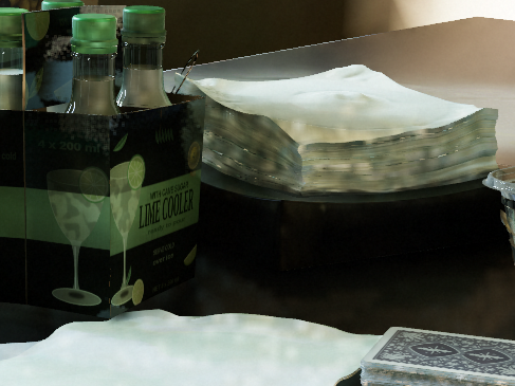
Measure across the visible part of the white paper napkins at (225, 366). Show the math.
Real size ≈ 17.3 cm
Edges: (18, 355), (356, 373)
Size in pixels = √((356 - 18)² + (373 - 355)²) = 338 px
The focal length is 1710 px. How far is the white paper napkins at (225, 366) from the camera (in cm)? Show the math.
Depth = focal length · real size / size in pixels = 1710 · 17.3 / 338 = 87.5 cm
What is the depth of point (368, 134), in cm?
113.1
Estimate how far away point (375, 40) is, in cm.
215.0
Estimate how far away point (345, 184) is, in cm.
112.2
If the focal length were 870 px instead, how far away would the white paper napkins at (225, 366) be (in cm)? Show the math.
Depth = focal length · real size / size in pixels = 870 · 17.3 / 338 = 44.5 cm
